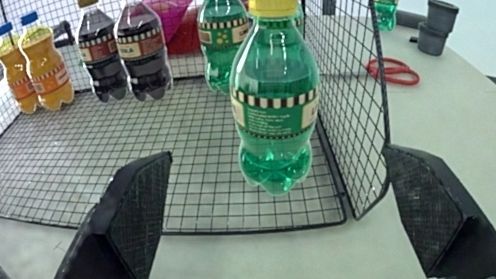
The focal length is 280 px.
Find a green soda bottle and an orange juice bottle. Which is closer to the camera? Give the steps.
Green soda bottle: at (276, 131), depth ≈ 17.7 cm
Orange juice bottle: at (47, 82), depth ≈ 33.4 cm
Depths: 17.7 < 33.4
Closer: green soda bottle
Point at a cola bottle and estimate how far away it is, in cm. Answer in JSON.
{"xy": [145, 35], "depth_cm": 29.8}
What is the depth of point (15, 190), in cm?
24.5
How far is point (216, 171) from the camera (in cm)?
26.0
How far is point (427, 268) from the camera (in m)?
0.066
